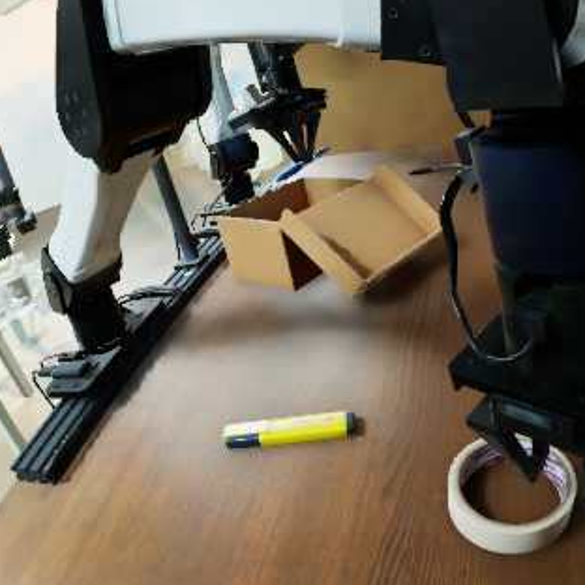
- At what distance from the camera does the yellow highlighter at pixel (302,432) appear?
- about 16 inches
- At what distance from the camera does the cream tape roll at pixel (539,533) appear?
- about 10 inches
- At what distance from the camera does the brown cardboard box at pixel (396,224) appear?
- about 27 inches
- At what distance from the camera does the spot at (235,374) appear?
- about 20 inches
